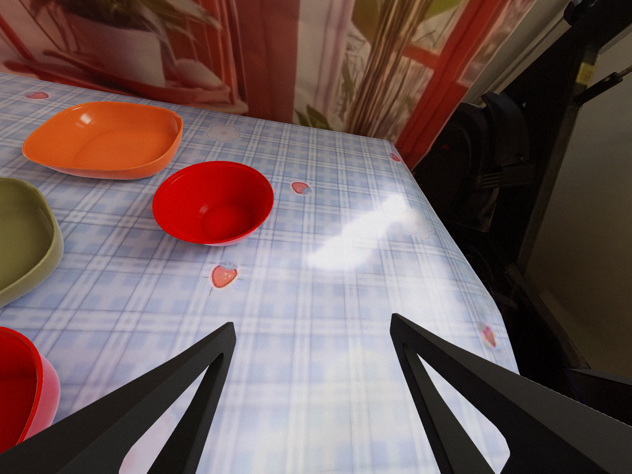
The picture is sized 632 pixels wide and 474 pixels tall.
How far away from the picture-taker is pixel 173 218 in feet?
0.611

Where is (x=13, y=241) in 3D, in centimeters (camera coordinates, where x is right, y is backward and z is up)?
(-28.8, -17.7, -0.4)

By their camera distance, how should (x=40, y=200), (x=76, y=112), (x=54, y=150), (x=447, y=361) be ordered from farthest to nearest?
1. (x=76, y=112)
2. (x=54, y=150)
3. (x=40, y=200)
4. (x=447, y=361)

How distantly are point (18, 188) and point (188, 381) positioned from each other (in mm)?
297

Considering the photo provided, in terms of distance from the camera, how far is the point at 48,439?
4.0 cm

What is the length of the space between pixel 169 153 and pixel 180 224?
11.9 centimetres

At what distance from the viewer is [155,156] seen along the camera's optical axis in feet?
0.864

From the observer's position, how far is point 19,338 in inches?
4.40

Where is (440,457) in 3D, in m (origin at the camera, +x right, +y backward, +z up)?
(0.046, -0.069, -0.082)

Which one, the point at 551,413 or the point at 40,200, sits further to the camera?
the point at 40,200

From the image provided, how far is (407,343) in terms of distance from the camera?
0.287 ft

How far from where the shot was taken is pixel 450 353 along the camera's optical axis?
64 millimetres

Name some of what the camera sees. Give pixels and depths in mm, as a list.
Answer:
- red bowl (213, 205): 232 mm
- orange square dish (78, 133): 253 mm

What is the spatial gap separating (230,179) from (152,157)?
136mm

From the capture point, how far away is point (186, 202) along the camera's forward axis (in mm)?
209

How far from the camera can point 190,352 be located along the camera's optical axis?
0.073 meters

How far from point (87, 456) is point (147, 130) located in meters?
0.392

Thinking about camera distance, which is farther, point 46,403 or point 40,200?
point 40,200
